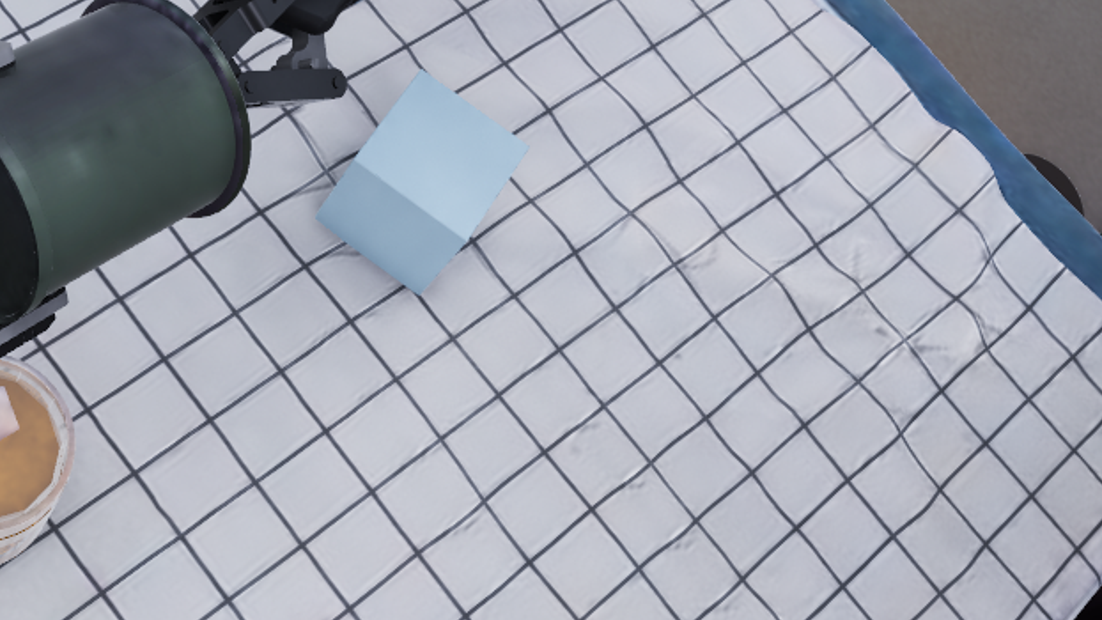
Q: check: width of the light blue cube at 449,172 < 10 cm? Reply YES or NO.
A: YES
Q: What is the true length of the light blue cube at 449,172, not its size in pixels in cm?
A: 9.8 cm
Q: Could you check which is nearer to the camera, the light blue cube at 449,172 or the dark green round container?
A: The dark green round container
